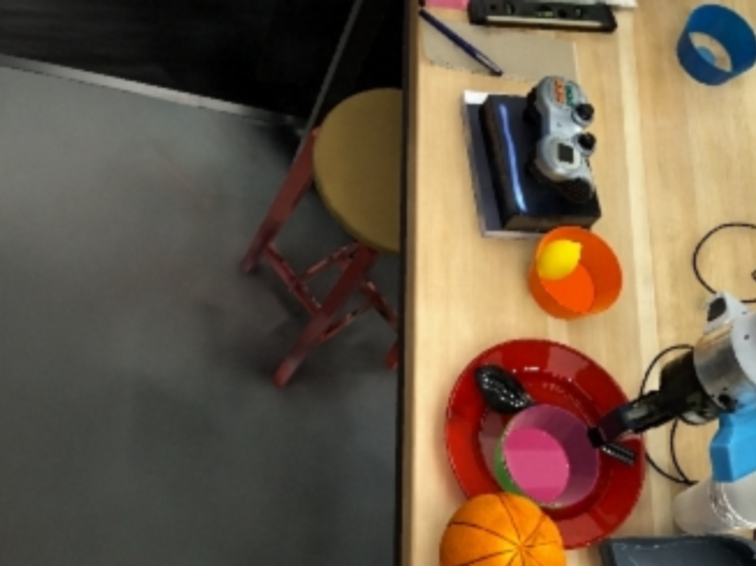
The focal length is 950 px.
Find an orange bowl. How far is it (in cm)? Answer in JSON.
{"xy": [590, 299], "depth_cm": 122.8}
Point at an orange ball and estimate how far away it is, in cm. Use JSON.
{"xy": [498, 564], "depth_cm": 96.5}
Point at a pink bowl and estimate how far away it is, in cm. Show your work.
Position in the image: (558, 477)
Opposite edges: (526, 409), (573, 503)
Span in the image = √((573 - 526)² + (503 - 409)²) = 105 px
Real span ≈ 11.9 cm
Distance = focal length × real span / span in the image = 950 × 11.9 / 105 = 107.7 cm
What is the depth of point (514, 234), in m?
1.215
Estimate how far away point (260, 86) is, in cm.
237.1
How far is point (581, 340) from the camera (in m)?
1.207
